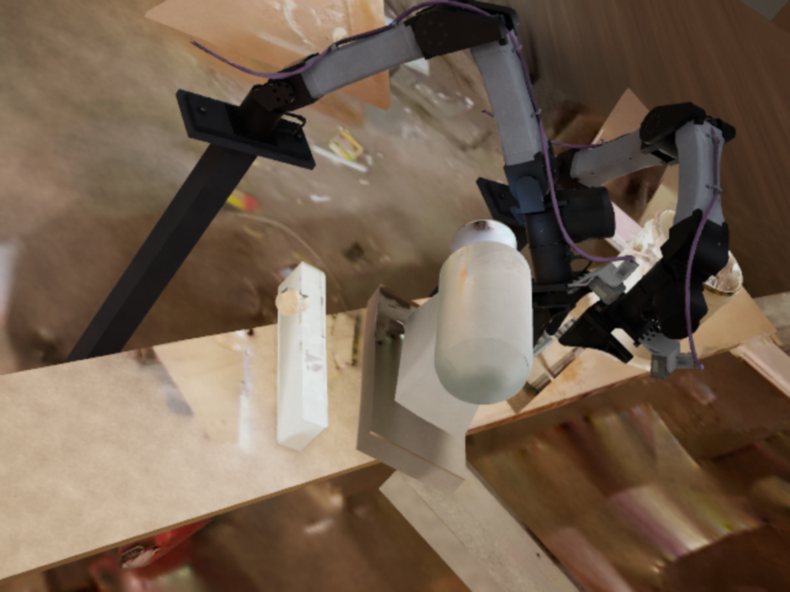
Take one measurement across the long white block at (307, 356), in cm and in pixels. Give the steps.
True span ≈ 6.5 cm
Edges: (277, 356), (325, 356)
Span in the image = 325 - 277 = 48 px
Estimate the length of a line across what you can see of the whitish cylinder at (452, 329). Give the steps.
True span ≈ 37.5 cm
Edges: (384, 463), (506, 225)
Span in the image = √((506 - 384)² + (463 - 225)²) = 267 px
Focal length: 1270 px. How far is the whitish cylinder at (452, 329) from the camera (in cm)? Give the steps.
Depth = focal length · true span / span in the image = 1270 · 37.5 / 267 = 178.4 cm
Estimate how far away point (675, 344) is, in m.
1.956
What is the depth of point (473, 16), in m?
1.733
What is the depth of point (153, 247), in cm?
212.0
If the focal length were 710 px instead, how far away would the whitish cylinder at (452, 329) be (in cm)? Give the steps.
Depth = focal length · true span / span in the image = 710 · 37.5 / 267 = 99.7 cm
